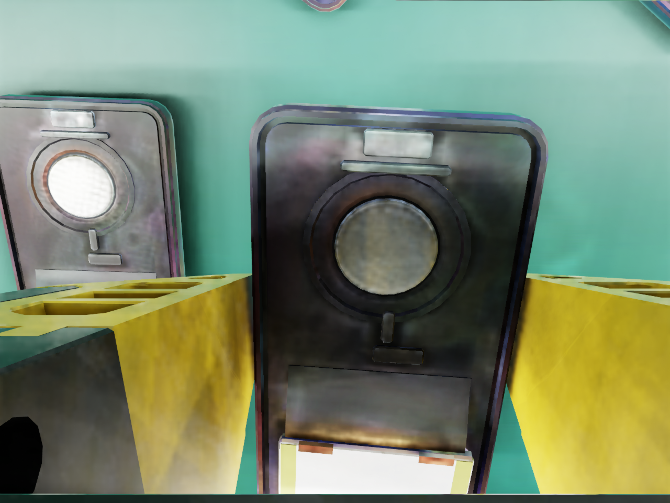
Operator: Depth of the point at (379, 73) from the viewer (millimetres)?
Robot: 137
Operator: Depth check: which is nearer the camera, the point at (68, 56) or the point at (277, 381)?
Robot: point at (277, 381)
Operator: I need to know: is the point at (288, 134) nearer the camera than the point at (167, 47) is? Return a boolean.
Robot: true
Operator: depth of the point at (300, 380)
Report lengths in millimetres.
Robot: 98
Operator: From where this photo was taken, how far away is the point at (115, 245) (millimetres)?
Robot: 144
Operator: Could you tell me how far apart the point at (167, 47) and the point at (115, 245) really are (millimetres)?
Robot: 54
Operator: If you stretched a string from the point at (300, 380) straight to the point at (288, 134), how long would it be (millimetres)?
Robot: 45
